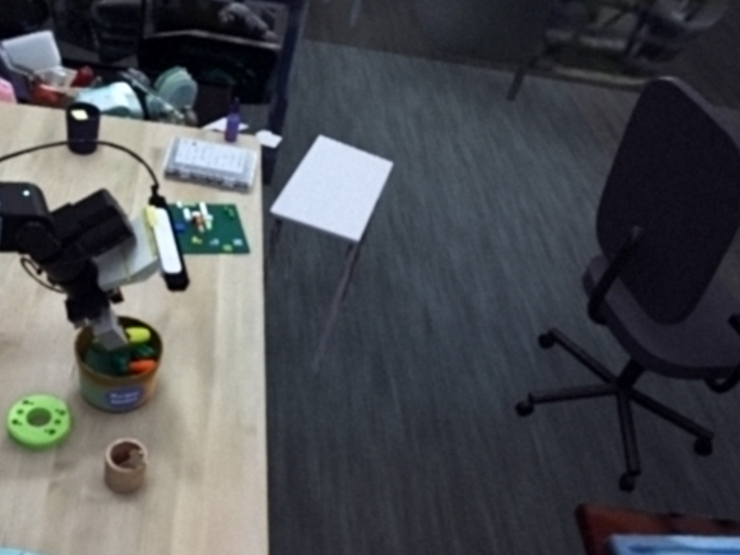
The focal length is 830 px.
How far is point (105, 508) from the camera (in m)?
1.16
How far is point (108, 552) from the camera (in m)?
1.11
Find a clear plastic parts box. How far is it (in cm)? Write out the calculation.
Position in the image: (223, 159)
Opposite edges: (166, 156), (252, 173)
Size in pixels = √((252 − 166)² + (173 − 156)²) = 88 px
Real size ≈ 18.7 cm
Depth = focal length × real size / size in pixels = 830 × 18.7 / 88 = 176.4 cm
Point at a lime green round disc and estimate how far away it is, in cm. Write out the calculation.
Position in the image: (41, 437)
Opposite edges: (6, 422), (69, 422)
Size in pixels = 69 − 6 = 63 px
Real size ≈ 9.0 cm
Depth = focal length × real size / size in pixels = 830 × 9.0 / 63 = 118.6 cm
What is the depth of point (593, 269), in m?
2.46
